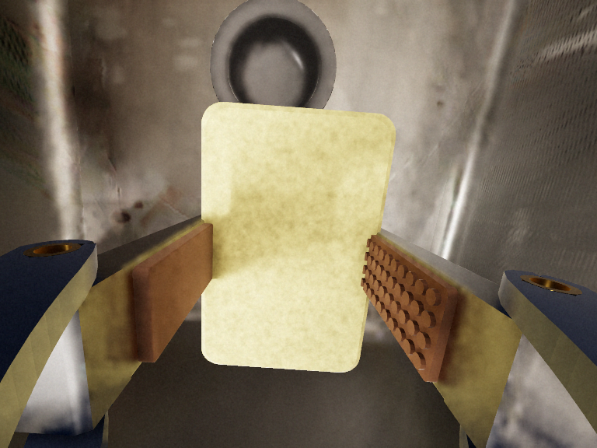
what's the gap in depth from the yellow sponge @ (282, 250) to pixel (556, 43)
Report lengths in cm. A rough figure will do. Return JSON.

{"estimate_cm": 10}

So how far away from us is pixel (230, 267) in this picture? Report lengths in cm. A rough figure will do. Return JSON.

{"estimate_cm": 8}

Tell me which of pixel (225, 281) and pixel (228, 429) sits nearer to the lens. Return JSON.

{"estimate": "pixel (225, 281)"}

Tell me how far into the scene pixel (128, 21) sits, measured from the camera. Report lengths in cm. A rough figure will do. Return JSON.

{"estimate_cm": 19}

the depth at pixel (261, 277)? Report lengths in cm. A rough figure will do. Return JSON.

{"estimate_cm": 8}

